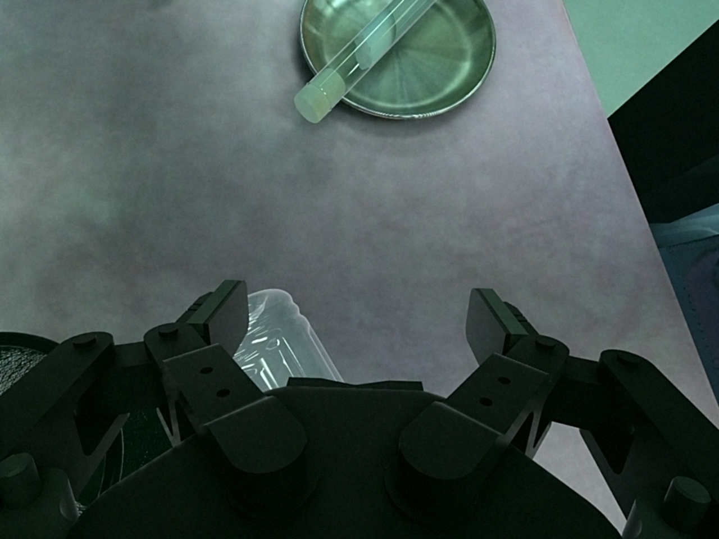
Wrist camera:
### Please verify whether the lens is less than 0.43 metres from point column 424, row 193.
Yes.

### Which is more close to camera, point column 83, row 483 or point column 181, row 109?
Point column 83, row 483.

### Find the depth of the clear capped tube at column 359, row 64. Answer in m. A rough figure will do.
Around 0.24 metres.

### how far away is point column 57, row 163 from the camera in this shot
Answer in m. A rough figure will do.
Around 0.25 metres.

